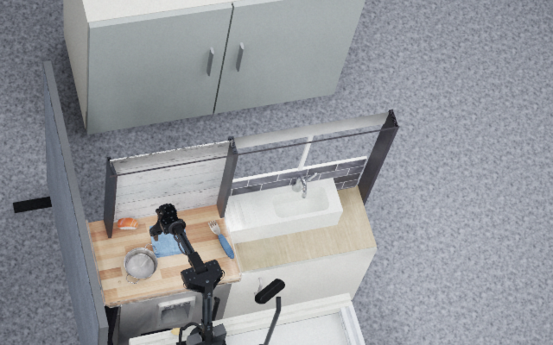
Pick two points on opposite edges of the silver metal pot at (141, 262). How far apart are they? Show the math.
True span ≈ 9.6 cm
Edges: (124, 266), (157, 260)
Span in the image = √((157 − 124)² + (266 − 260)²) = 34 px
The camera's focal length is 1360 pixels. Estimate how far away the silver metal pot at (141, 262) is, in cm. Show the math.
Depth = focal length × true span ÷ span in the image = 1360 × 9.6 ÷ 34 = 384.0 cm
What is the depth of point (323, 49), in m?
4.574
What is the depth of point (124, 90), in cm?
447.3
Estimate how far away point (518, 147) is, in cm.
494.1
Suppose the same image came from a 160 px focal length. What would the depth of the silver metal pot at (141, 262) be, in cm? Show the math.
Depth = focal length × true span ÷ span in the image = 160 × 9.6 ÷ 34 = 45.2 cm
